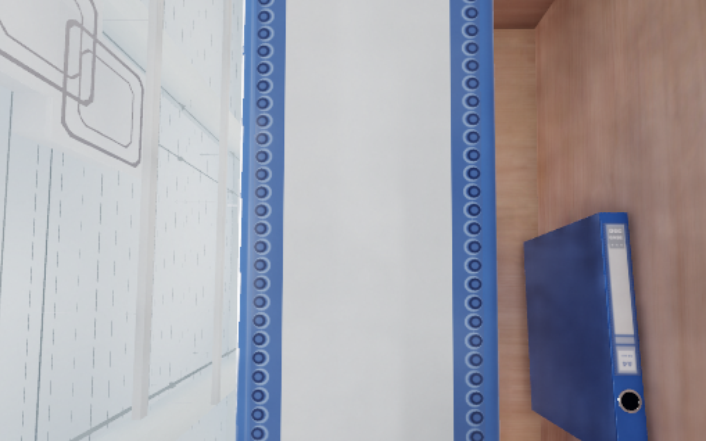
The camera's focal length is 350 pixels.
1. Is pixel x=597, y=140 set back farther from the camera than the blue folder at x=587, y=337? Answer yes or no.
Yes.
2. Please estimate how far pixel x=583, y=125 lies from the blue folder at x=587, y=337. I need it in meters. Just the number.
0.336
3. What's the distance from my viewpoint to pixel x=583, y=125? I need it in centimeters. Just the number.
57.7
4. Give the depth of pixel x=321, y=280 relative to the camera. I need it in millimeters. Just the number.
48
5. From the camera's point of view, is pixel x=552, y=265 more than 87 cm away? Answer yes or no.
No.
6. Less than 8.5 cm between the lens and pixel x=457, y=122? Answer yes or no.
Yes.
